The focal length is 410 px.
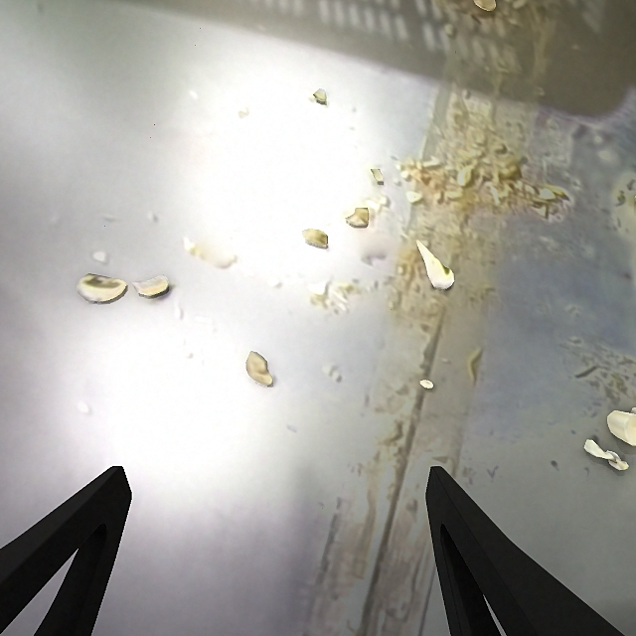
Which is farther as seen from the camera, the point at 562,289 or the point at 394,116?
the point at 394,116

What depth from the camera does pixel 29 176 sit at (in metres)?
0.288

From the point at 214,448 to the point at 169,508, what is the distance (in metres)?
0.040

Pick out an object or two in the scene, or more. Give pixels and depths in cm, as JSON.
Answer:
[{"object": "slice", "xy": [154, 284], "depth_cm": 26.5}]

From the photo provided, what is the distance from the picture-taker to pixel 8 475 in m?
0.239

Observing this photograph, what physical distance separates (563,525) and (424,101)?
0.291m

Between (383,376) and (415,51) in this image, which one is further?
(415,51)

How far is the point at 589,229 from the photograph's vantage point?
10.92 inches

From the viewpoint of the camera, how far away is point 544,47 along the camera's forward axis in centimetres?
31.5

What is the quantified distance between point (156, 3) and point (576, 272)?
14.74 inches

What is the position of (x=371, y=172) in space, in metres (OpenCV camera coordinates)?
(0.037, -0.102, 0.288)

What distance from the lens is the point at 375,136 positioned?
0.970 ft

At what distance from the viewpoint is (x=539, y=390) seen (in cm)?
25.1

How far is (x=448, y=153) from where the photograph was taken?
0.292 metres

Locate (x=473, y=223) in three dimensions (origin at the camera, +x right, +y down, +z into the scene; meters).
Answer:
(0.105, -0.064, 0.278)

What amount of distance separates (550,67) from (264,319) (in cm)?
28.7

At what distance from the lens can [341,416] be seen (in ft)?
0.810

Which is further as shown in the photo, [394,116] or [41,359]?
[394,116]
